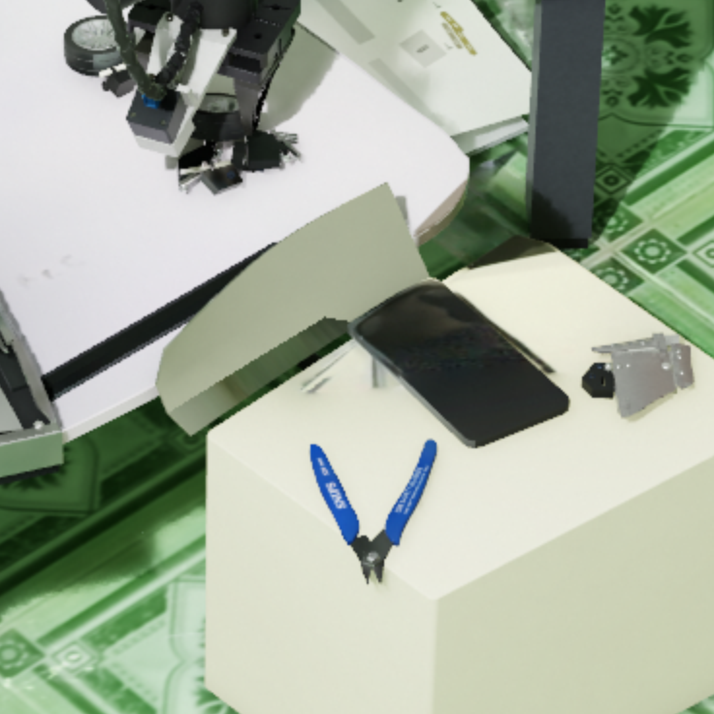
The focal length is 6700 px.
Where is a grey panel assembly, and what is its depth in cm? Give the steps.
Location: (637, 377)
Endpoints: (584, 388), (692, 364)
Apparent size = √((692 - 584)² + (388 - 364)²) = 111 px
True size ≈ 7.5 cm
Depth = focal length · true size / apparent size = 6700 · 7.5 / 111 = 452.7 cm
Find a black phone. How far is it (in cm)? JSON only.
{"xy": [503, 400], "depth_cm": 435.0}
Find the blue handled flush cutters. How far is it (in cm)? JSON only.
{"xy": [392, 528], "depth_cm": 425.9}
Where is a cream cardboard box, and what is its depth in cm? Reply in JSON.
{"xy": [551, 647], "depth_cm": 433.4}
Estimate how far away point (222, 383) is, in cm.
434.3
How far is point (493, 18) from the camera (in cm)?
501.4
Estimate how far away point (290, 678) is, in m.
4.390
